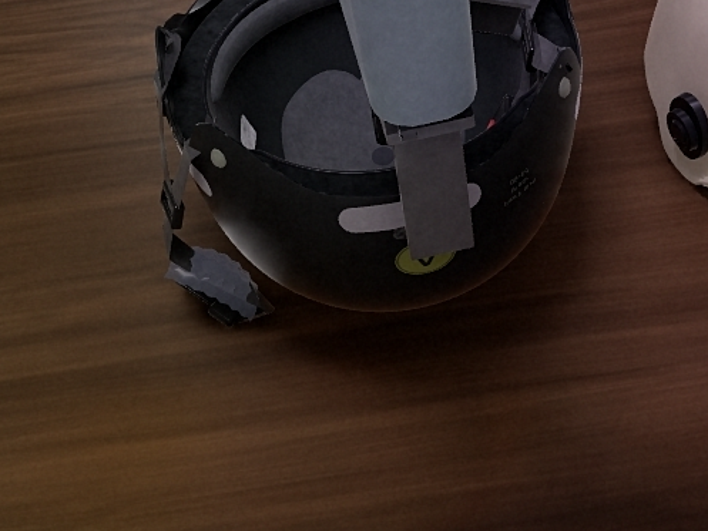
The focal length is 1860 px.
Give the depth of the spot at pixel (304, 308) relative to the camera. (in centimeters) Answer in JSON.
Answer: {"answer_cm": 101.9}
Give the depth of the spot at pixel (594, 276) relative to the camera. (in centimeters) Answer in JSON.
Answer: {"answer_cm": 101.2}
Give the depth of the spot at pixel (546, 471) relative to the camera. (in centimeters) Answer in JSON.
Answer: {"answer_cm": 93.0}
